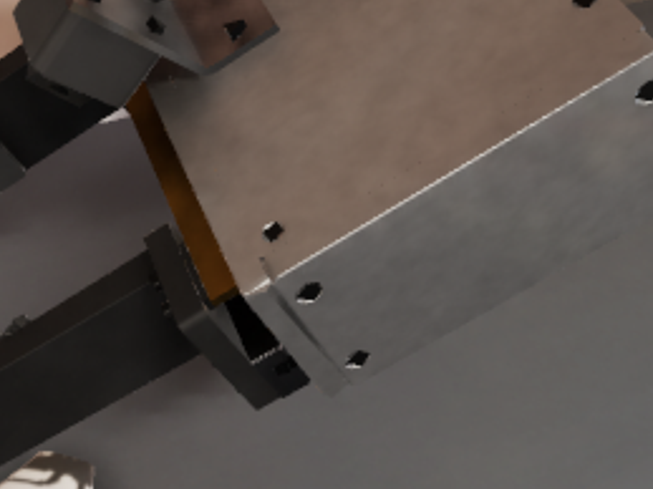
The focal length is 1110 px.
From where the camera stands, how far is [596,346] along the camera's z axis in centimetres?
41.8

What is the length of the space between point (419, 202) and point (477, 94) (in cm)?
2.3

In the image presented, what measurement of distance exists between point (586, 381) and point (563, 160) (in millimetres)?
209

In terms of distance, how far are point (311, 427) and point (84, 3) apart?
179mm

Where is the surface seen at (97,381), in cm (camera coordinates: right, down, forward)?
(-5.0, 3.0, 23.9)

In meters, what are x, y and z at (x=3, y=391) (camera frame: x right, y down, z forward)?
(-0.069, 0.031, 0.231)

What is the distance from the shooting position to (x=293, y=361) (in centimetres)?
22.6

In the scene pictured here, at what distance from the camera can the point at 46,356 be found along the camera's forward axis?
228 millimetres

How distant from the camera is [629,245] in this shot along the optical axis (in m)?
0.47

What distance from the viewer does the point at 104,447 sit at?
12.95 inches

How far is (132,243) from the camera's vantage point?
1.311 ft

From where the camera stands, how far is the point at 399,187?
203mm

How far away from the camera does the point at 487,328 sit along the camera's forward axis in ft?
1.35

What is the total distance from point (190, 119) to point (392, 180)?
5.2 cm

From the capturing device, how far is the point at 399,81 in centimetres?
21.7

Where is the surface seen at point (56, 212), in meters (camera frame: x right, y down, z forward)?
(-0.099, -0.012, 0.402)
